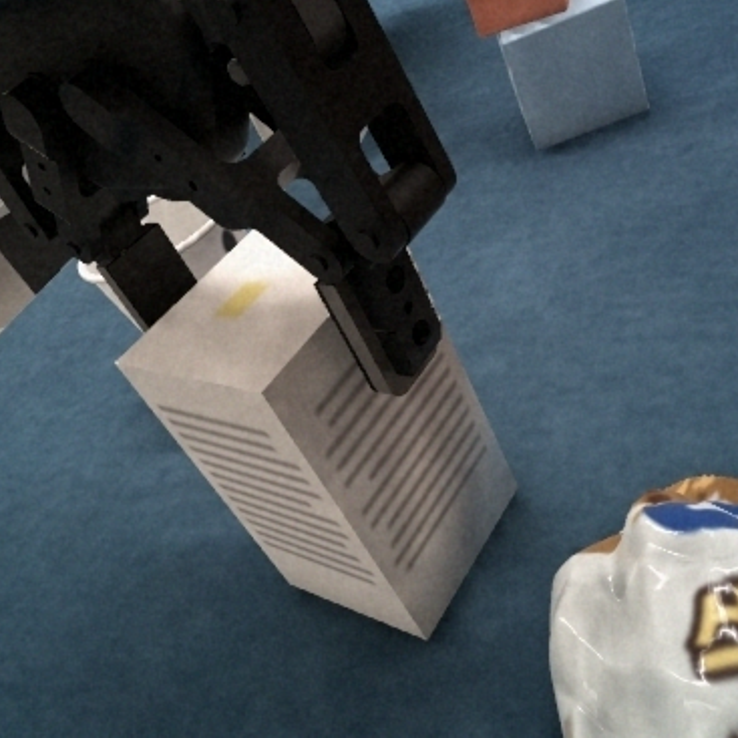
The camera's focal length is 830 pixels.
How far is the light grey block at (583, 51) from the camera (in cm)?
43.1
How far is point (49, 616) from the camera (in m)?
0.330
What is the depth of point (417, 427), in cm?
23.8
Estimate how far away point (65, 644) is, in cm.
31.4
